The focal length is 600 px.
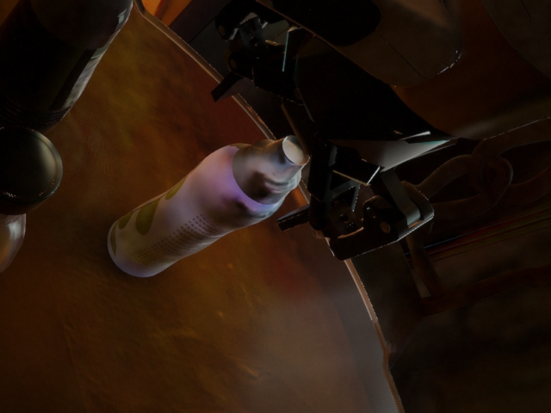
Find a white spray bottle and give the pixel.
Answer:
(214, 202)

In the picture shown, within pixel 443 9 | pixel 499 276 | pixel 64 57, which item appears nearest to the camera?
pixel 443 9

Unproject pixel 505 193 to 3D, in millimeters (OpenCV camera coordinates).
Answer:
(406, -24, 1060)

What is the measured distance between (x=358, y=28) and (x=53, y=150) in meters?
0.15

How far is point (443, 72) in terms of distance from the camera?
0.18 m

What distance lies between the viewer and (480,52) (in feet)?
0.56

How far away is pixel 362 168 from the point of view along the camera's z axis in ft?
0.93

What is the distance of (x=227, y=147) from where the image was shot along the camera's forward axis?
0.38m

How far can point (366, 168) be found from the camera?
0.28 m

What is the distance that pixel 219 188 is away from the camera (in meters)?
0.37

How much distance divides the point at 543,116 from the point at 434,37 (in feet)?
0.17

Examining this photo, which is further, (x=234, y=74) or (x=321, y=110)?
(x=234, y=74)

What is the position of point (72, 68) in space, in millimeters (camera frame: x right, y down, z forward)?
(-129, -88, 384)

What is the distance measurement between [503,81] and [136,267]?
351 mm

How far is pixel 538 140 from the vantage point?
100.9 cm

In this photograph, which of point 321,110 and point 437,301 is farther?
point 437,301

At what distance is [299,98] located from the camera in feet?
0.94
